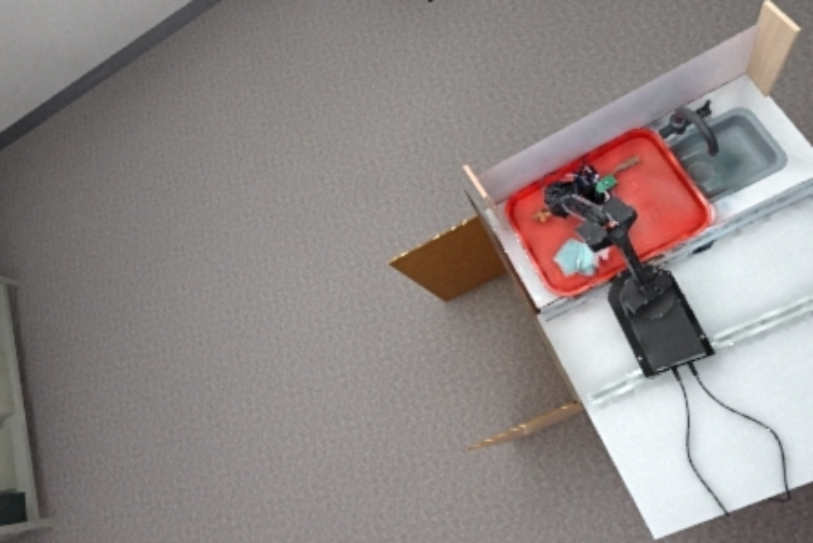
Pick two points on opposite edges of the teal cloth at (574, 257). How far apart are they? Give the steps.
Actual span ≈ 9.2 cm
Edges: (564, 244), (587, 275)
Apparent span = sqrt((587 - 564)^2 + (275 - 244)^2) = 39 px
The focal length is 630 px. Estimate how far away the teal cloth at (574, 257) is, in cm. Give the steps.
Distance = focal length * actual span / apparent span = 630 * 9.2 / 39 = 148.6 cm
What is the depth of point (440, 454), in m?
2.249
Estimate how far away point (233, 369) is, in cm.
267.2
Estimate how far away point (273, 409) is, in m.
2.549
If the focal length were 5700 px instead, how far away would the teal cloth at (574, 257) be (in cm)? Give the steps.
Distance = focal length * actual span / apparent span = 5700 * 9.2 / 39 = 1344.6 cm
